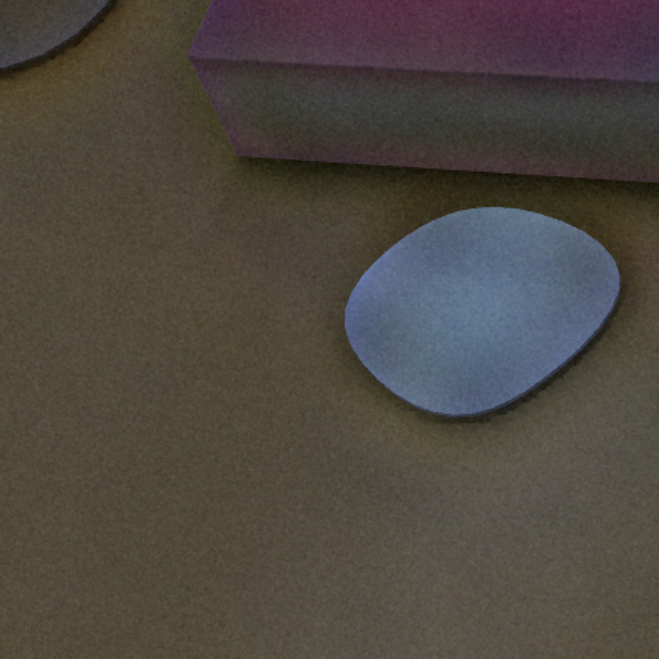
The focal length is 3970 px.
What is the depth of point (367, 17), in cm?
54.2
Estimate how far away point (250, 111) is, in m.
0.55
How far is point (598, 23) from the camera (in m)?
0.53
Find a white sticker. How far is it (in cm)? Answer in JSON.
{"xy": [434, 344], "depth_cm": 52.7}
